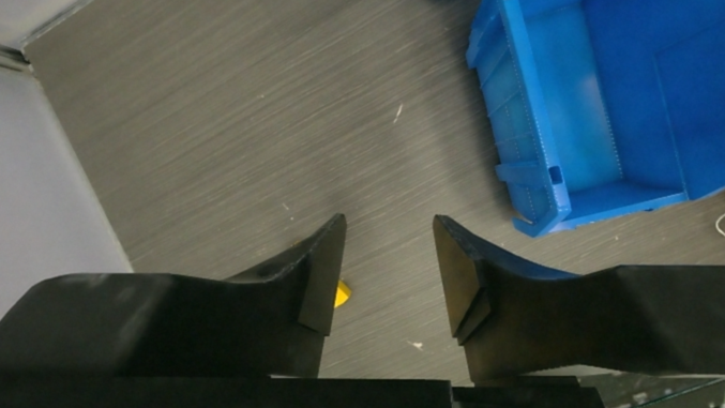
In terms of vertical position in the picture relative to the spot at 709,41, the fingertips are further down.
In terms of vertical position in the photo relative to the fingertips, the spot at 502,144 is further up.
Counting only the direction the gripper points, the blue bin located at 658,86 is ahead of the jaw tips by 127 millimetres.
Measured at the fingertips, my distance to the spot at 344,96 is 206 millimetres.
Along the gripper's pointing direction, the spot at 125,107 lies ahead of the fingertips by 206 millimetres.
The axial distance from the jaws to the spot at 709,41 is 114 millimetres.
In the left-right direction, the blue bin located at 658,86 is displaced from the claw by 238 millimetres right.
